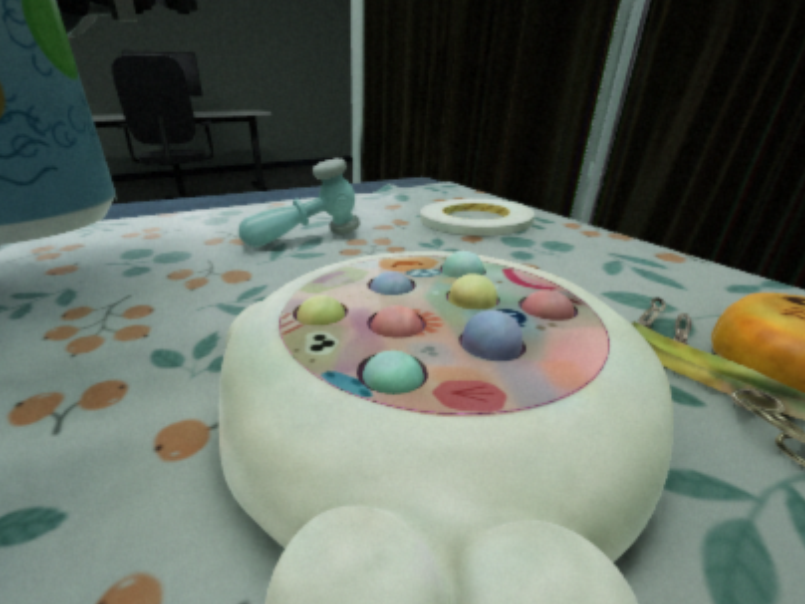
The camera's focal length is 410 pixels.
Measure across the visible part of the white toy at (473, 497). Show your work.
True size ≈ 13.7 cm
Opposite edges: (221, 466), (649, 519)
Size in the image = √((649 - 221)² + (519 - 466)²) = 431 px
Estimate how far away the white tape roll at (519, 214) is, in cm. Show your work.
True size ≈ 12.3 cm
Opposite edges: (420, 217), (533, 217)
Size in the image = 533 - 420 = 113 px
Depth = focal length · true size / size in the image = 410 · 12.3 / 113 = 44.6 cm
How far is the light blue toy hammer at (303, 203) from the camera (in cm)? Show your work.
True size ≈ 10.7 cm
Opposite edges: (249, 215), (354, 193)
Size in the image = √((354 - 249)² + (215 - 193)²) = 107 px
Depth = focal length · true size / size in the image = 410 · 10.7 / 107 = 41.0 cm
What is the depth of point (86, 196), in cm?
12.2
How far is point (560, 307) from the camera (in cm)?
17.6
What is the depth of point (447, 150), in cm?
89.1
